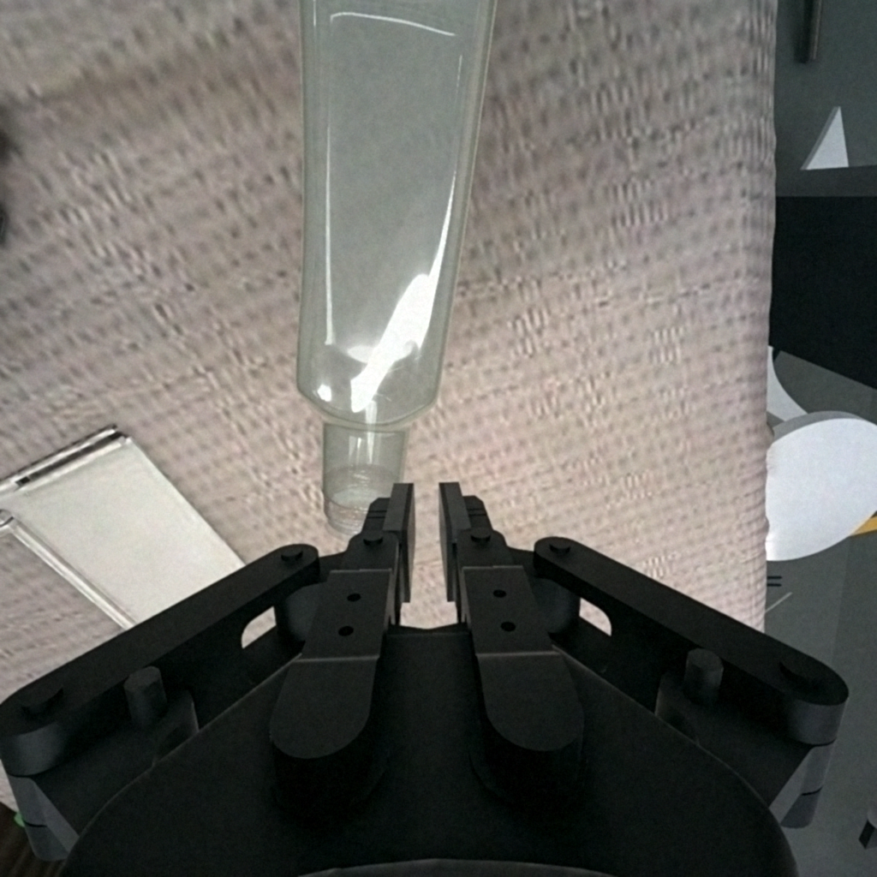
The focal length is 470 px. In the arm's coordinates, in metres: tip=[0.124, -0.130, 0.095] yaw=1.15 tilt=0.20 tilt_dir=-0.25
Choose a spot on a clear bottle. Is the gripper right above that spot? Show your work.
Clear bottle: pixel (368, 234)
Spot straight below the gripper: (418, 399)
Error right in the picture: about -0.015 m
Error up in the picture: about 0.083 m
Picture right, in the arm's axes = (cos(yaw), sin(yaw)) = (cos(1.15), sin(1.15)) = (0.408, 0.913)
Picture up, in the arm's axes = (-sin(yaw), cos(yaw)) = (-0.913, 0.408)
Move = error right * picture right + error up * picture up = -0.015 * (0.408, 0.913) + 0.083 * (-0.913, 0.408) = (-0.082, 0.020) m
Goal = tip + move = (0.124, -0.130) + (-0.082, 0.020) = (0.042, -0.110) m
Length of the move = sqrt((-0.082)^2 + 0.020^2) = 0.084 m
Lined up (within 0.02 m)? 0.084 >= 0.02, so no
